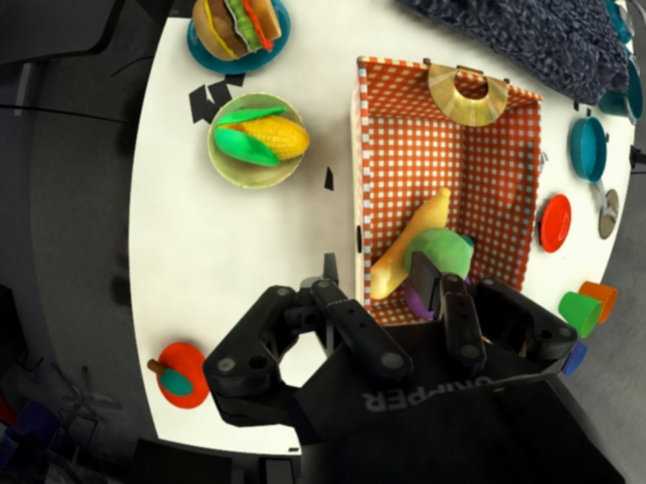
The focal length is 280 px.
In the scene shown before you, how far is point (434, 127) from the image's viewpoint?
269mm

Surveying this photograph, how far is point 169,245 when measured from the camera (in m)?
0.265

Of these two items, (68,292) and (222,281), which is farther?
(68,292)

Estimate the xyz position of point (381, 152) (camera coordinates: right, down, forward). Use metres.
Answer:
(0.059, -0.090, 0.269)

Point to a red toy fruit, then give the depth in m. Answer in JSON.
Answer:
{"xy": [190, 381], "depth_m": 0.253}

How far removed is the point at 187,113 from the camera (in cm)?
22.9

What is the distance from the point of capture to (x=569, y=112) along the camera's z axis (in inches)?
11.60

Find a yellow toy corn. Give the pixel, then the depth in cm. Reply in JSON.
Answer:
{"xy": [257, 132], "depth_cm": 19.8}

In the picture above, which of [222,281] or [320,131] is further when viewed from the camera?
[222,281]

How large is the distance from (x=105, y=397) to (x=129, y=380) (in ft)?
1.144

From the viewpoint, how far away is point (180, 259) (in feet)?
0.890

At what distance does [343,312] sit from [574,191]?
19.63 inches

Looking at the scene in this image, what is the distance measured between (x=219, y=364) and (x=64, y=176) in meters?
1.364

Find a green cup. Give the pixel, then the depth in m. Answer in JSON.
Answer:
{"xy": [584, 317], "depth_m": 0.342}

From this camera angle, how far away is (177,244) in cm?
26.6

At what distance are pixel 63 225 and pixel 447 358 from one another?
1.465 meters

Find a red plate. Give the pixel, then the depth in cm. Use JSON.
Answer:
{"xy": [551, 226], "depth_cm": 34.3}

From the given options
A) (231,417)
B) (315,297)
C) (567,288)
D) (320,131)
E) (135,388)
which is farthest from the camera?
(135,388)

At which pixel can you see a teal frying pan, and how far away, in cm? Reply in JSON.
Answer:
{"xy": [588, 152], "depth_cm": 32.1}

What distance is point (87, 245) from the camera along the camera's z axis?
37.14 inches

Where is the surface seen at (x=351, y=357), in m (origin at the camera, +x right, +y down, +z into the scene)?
(0.009, 0.037, 0.084)

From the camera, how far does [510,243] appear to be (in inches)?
9.63
